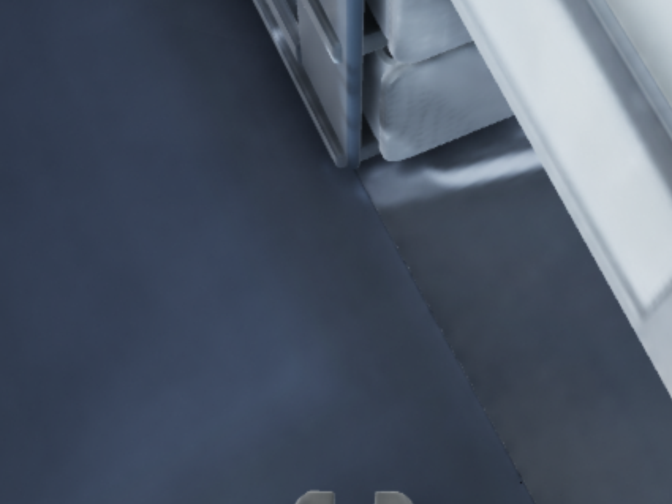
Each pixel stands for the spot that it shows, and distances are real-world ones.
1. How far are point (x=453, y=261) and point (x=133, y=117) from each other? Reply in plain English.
The distance separating point (x=453, y=261) and point (x=133, y=117) is roughly 86mm.
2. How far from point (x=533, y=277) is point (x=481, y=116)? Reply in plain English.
Going straight from point (x=481, y=116) to point (x=533, y=277) covers 40mm.
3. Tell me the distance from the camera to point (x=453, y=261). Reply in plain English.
The camera sees point (x=453, y=261) at a depth of 249mm.
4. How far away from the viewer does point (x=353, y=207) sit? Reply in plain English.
The camera sees point (x=353, y=207) at a depth of 253mm.
